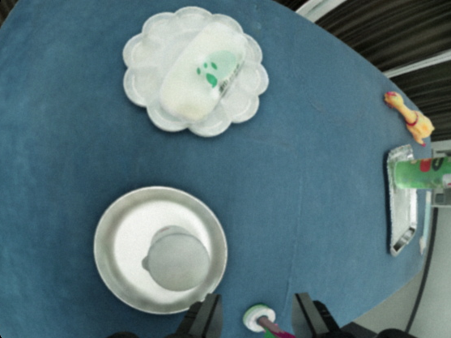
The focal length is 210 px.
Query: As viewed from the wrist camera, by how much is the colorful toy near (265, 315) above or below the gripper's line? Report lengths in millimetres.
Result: Just 103 mm down.
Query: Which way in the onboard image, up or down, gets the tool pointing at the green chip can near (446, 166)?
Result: Should be up.
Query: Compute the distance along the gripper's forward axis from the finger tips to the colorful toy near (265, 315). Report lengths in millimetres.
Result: That'd be 142 mm.
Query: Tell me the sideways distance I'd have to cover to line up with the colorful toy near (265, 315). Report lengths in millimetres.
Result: It's 13 mm right.
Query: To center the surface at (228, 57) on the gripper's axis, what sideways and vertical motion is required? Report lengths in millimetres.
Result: Go 28 mm left and 194 mm up.
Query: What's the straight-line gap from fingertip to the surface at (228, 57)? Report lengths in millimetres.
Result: Close to 217 mm.
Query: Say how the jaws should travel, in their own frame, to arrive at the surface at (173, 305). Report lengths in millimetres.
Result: Go 89 mm left, 68 mm down and 101 mm forward.
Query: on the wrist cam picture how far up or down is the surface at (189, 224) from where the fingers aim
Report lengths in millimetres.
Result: A correction of 24 mm up.
